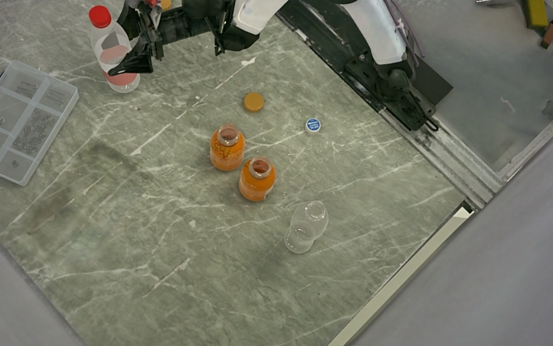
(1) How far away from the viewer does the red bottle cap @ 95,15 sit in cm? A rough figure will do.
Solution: approx. 93 centimetres
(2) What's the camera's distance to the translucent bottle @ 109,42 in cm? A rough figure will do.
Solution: approx. 98 centimetres
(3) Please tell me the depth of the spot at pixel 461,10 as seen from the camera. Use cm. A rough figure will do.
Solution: approx. 132 centimetres
